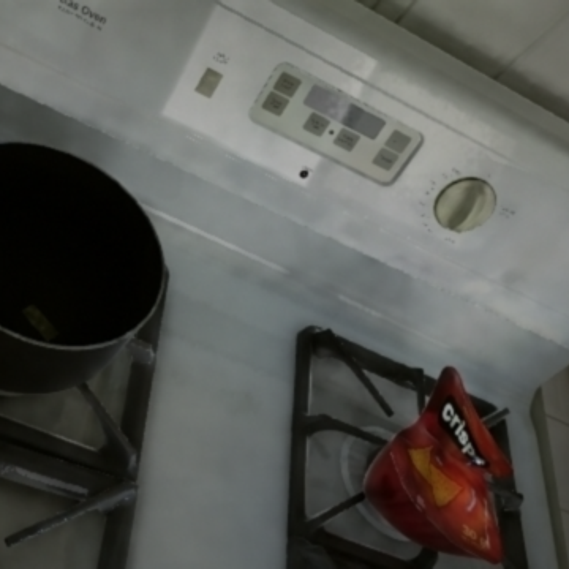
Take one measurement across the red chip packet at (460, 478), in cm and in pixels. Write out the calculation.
True span ≈ 11.5 cm
Opposite edges: (413, 541), (492, 437)
Apparent span = √((492 − 413)² + (541 − 437)²) = 131 px
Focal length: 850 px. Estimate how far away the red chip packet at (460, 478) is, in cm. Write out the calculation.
Distance from the camera = focal length × true span ÷ apparent span = 850 × 11.5 ÷ 131 = 74.6 cm
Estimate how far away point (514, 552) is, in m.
0.815
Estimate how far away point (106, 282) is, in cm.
72.5
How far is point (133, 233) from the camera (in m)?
0.693
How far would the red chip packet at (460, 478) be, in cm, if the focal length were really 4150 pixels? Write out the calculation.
Distance from the camera = focal length × true span ÷ apparent span = 4150 × 11.5 ÷ 131 = 364.3 cm
